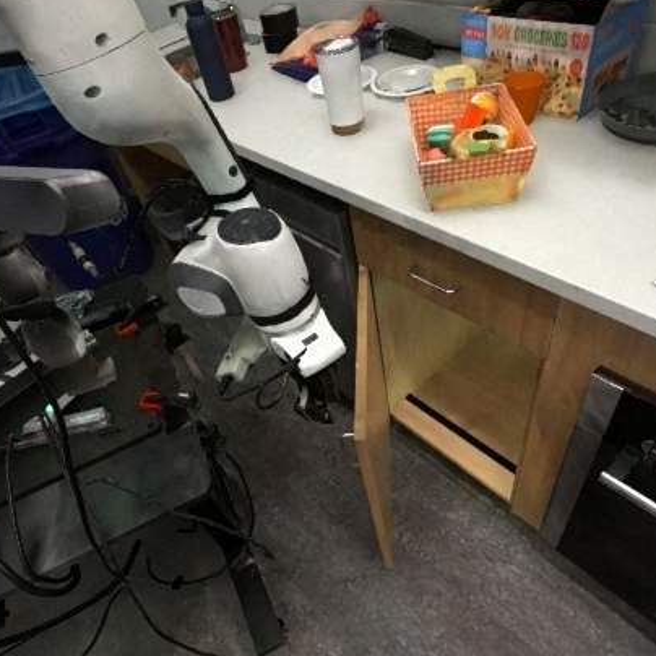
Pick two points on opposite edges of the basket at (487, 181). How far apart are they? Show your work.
Physical span ≈ 17.5 cm
Opposite edges: (414, 145), (525, 126)
Apparent span = √((525 - 414)² + (145 - 126)²) = 113 px
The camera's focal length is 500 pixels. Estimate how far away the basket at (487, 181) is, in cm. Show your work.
Distance from the camera = focal length × physical span / apparent span = 500 × 17.5 / 113 = 77.4 cm
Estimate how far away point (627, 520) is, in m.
0.891
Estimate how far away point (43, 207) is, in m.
0.245
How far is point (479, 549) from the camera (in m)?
1.317
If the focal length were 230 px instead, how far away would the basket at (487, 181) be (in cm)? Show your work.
Distance from the camera = focal length × physical span / apparent span = 230 × 17.5 / 113 = 35.6 cm
